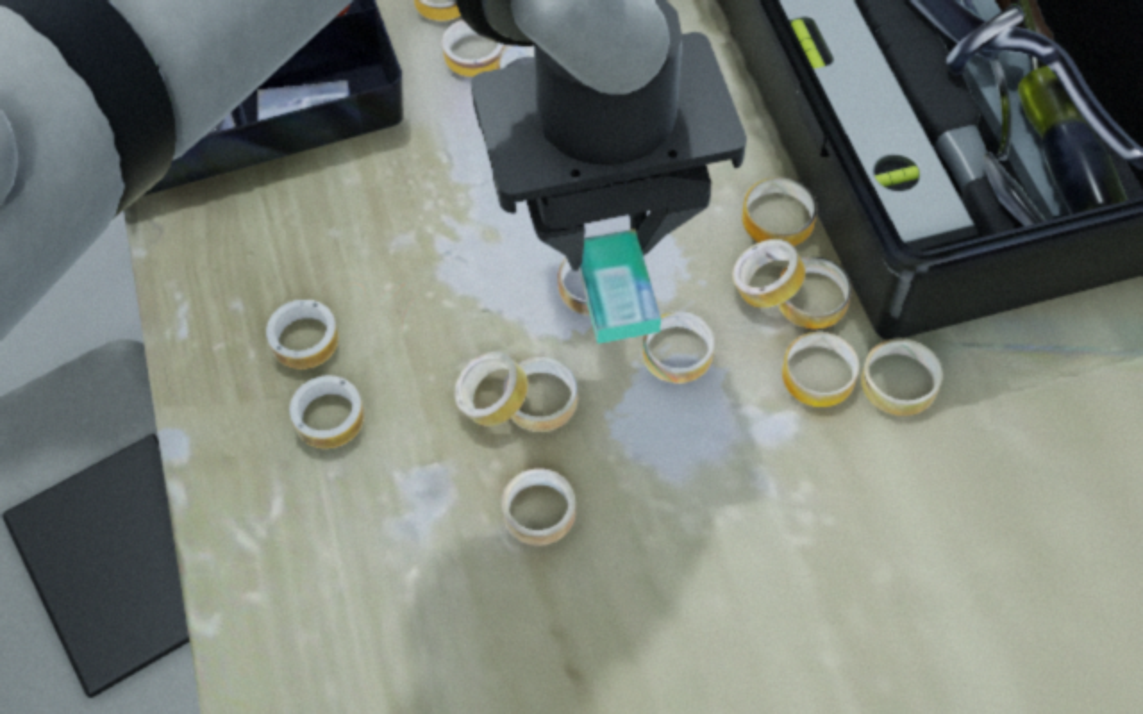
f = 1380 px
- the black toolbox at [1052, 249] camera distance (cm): 66.5
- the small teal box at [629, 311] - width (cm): 3.1
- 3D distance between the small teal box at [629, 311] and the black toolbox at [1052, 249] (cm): 21.3
